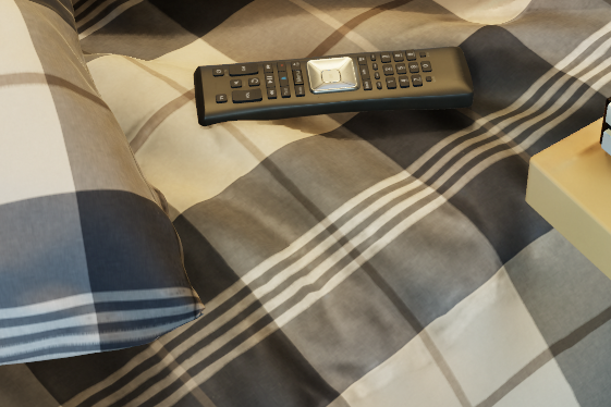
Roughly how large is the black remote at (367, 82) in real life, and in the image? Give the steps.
True size ≈ 19.1 cm
Endpoints: (195, 96), (470, 75)
Size in pixels = √((470 − 195)² + (96 − 75)²) = 276 px
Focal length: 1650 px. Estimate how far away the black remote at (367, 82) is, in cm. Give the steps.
Distance from the camera = focal length × true size ÷ size in pixels = 1650 × 19.1 ÷ 276 = 114.2 cm
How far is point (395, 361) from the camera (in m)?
1.073
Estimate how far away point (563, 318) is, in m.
1.118
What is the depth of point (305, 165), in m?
1.115
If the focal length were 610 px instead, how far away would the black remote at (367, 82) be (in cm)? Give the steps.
Distance from the camera = focal length × true size ÷ size in pixels = 610 × 19.1 ÷ 276 = 42.2 cm
